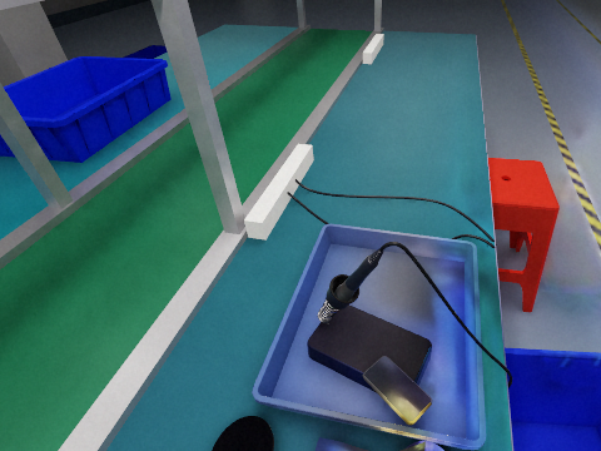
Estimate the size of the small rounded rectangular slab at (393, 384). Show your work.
Physical size ≈ 8.1 cm
Edges: (373, 364), (423, 414)
Size in pixels = √((423 − 373)² + (414 − 364)²) = 71 px
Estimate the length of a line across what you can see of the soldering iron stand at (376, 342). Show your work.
Physical size ≈ 15.6 cm
Edges: (319, 312), (426, 368)
Size in pixels = √((426 − 319)² + (368 − 312)²) = 121 px
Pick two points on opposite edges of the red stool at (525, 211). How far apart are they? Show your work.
Physical size ≈ 52.2 cm
Edges: (521, 160), (534, 304)
Size in pixels = √((534 − 521)² + (304 − 160)²) = 145 px
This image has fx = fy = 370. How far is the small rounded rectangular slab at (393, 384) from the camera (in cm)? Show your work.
Distance from the camera = focal length × physical size ÷ size in pixels = 370 × 8.1 ÷ 71 = 42.2 cm
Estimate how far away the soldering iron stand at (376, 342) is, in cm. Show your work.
Distance from the camera = focal length × physical size ÷ size in pixels = 370 × 15.6 ÷ 121 = 47.7 cm
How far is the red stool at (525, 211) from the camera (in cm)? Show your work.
Distance from the camera = focal length × physical size ÷ size in pixels = 370 × 52.2 ÷ 145 = 133.2 cm
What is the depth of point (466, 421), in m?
0.448
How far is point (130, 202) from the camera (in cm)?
80.9
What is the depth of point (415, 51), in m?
1.629
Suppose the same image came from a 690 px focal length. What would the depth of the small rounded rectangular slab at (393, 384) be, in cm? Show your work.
Distance from the camera = focal length × physical size ÷ size in pixels = 690 × 8.1 ÷ 71 = 78.7 cm
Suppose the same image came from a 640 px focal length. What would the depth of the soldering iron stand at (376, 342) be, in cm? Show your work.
Distance from the camera = focal length × physical size ÷ size in pixels = 640 × 15.6 ÷ 121 = 82.5 cm
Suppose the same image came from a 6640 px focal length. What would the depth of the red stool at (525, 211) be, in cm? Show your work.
Distance from the camera = focal length × physical size ÷ size in pixels = 6640 × 52.2 ÷ 145 = 2390.4 cm
